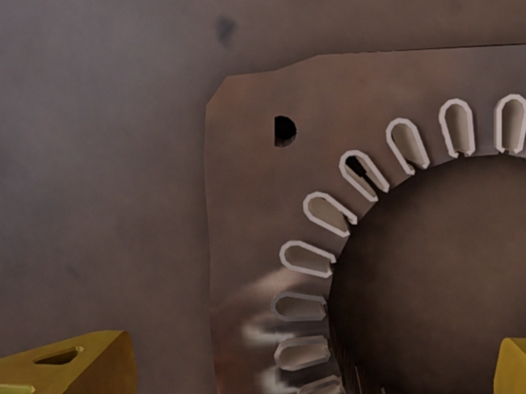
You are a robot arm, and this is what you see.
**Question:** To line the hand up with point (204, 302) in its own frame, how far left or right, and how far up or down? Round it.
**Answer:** Left 3cm and down 3cm

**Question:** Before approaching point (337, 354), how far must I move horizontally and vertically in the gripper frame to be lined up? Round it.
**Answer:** Right 1cm and down 3cm

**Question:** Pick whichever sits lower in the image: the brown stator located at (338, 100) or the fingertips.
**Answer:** The fingertips

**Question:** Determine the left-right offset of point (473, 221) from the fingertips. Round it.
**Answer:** Right 4cm

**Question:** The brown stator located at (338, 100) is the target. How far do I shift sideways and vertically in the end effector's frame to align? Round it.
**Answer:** Right 1cm and up 3cm

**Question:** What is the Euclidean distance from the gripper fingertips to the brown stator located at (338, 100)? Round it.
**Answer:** 5cm

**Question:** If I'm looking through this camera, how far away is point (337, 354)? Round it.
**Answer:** 13cm

